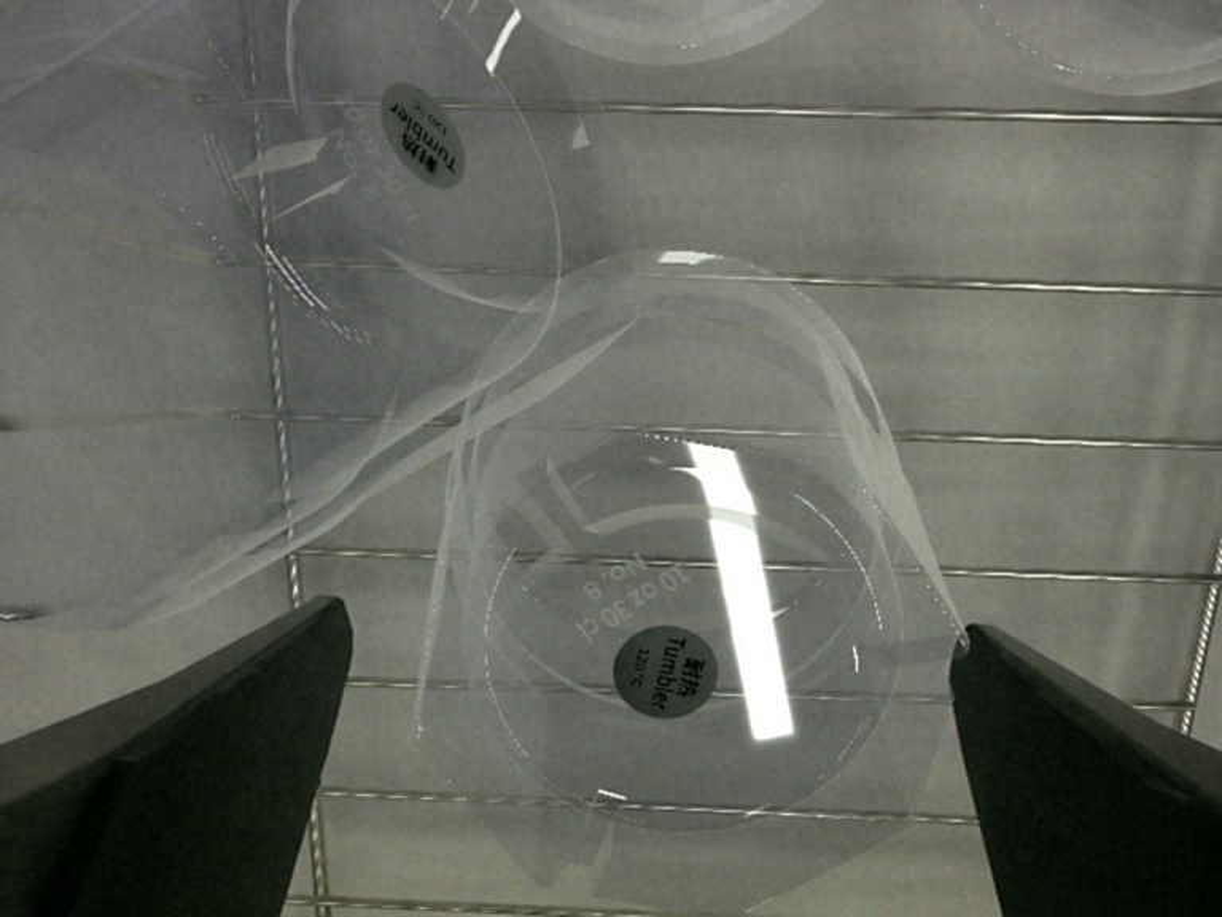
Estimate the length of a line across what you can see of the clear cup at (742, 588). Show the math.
Actual size ≈ 5.9 cm
Edge pixels: (439, 542), (961, 622)
Size in the image = sqrt((961 - 439)^2 + (622 - 542)^2) = 528 px
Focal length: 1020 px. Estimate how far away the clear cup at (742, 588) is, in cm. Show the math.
Distance from the camera = focal length * actual size / size in the image = 1020 * 5.9 / 528 = 11.4 cm
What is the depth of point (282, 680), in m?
0.121
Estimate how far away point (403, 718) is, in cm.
25.9
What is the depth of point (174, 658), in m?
0.257
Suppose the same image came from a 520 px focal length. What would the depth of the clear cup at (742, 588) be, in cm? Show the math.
Distance from the camera = focal length * actual size / size in the image = 520 * 5.9 / 528 = 5.8 cm
